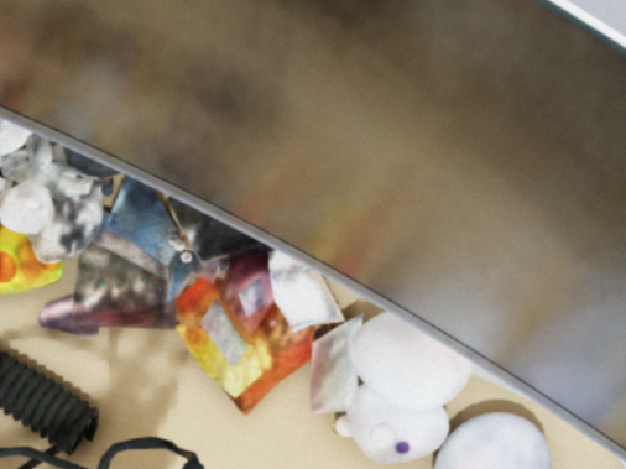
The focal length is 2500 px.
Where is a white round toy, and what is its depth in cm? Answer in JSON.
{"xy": [418, 394], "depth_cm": 124.5}
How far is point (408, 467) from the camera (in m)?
1.289
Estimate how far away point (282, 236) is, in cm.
119.7
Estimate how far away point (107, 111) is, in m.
1.155
